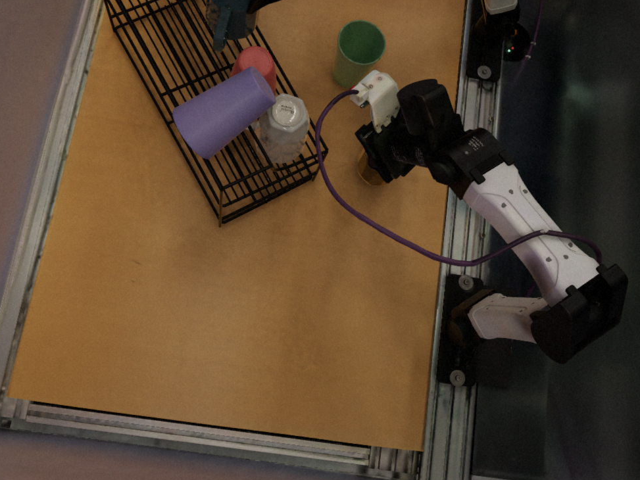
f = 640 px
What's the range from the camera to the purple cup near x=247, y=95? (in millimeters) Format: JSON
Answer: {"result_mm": 872}
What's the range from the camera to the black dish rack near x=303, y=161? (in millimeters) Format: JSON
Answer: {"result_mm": 1018}
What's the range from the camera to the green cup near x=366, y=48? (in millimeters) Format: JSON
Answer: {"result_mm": 1211}
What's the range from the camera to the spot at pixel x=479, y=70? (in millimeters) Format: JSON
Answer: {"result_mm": 1291}
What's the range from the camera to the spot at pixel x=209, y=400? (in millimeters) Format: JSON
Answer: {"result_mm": 1098}
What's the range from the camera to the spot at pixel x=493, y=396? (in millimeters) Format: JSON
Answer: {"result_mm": 1180}
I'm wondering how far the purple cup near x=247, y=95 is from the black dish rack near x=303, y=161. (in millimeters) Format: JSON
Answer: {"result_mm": 179}
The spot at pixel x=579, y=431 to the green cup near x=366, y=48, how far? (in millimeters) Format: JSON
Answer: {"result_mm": 817}
